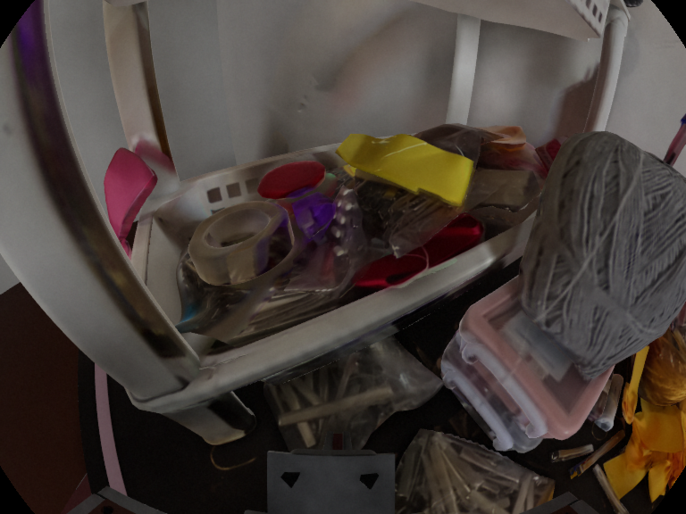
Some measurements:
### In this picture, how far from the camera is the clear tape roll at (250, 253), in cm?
Approx. 13.2 cm.

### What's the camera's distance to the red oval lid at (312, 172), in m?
Approx. 0.204 m.

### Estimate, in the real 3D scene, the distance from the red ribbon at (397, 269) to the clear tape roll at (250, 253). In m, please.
Approx. 0.073 m.

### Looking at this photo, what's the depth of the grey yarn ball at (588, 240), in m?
Approx. 0.076 m.

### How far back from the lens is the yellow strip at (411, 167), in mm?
Approx. 173 mm.

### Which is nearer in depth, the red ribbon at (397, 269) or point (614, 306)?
Point (614, 306).

